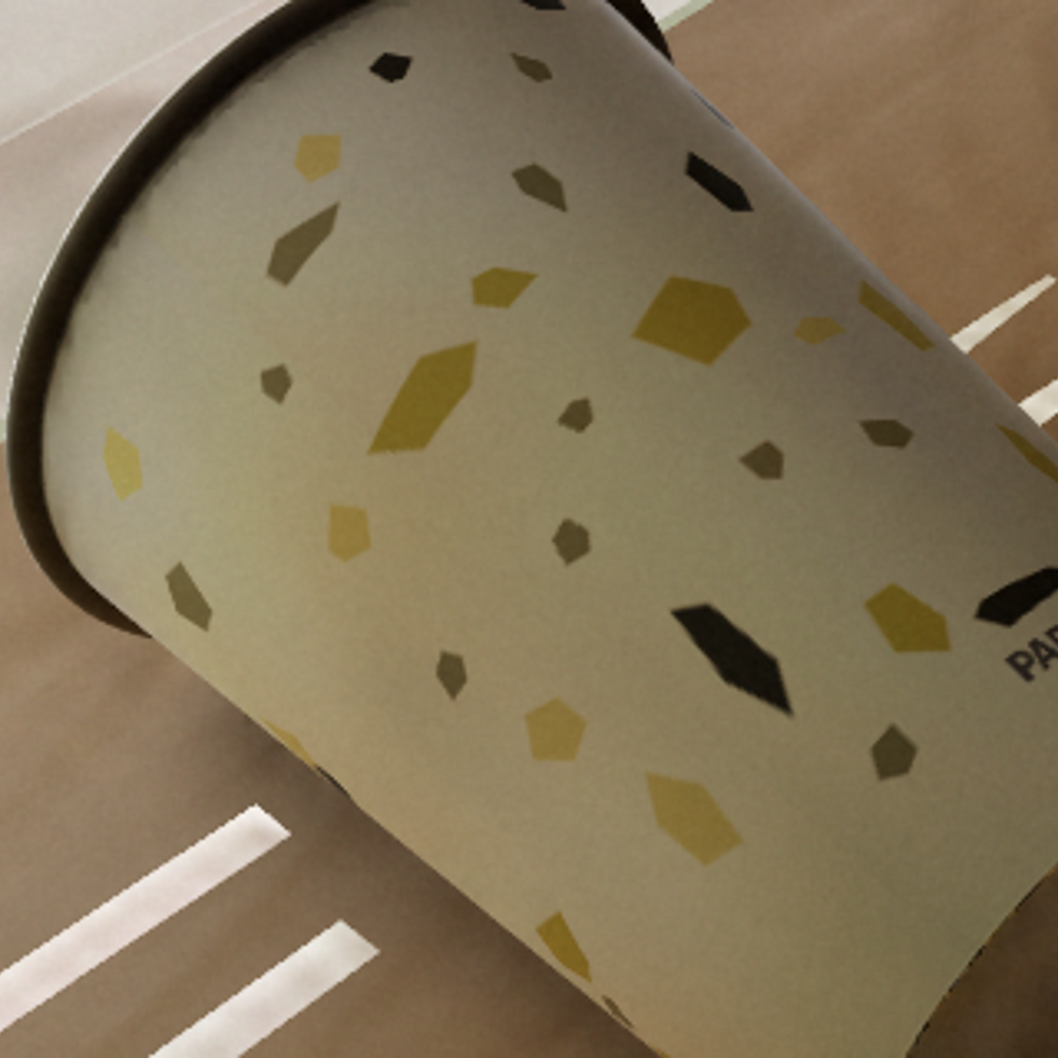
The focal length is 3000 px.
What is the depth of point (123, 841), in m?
0.317
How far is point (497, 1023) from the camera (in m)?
0.296
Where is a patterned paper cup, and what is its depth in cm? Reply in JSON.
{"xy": [867, 593], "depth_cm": 24.6}
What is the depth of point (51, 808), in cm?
32.1
